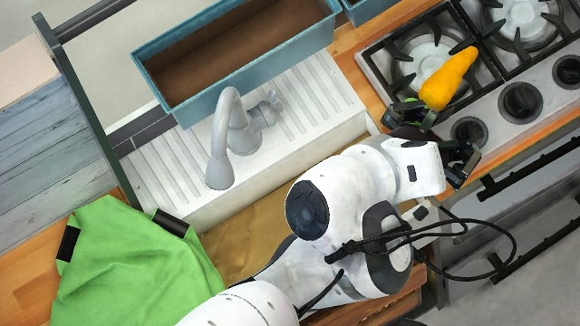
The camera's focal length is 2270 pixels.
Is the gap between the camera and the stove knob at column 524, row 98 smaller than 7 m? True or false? True.
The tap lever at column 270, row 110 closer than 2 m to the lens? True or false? False.
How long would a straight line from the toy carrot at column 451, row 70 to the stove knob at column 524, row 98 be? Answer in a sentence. The segment joining the toy carrot at column 451, row 70 and the stove knob at column 524, row 98 has a length of 0.10 m.
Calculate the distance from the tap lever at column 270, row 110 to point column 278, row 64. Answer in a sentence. The distance of the tap lever at column 270, row 110 from point column 278, row 64 is about 0.06 m.
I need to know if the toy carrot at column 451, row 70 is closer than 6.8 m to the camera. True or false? True.
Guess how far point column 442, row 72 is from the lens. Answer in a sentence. Point column 442, row 72 lies at roughly 2.96 m from the camera.
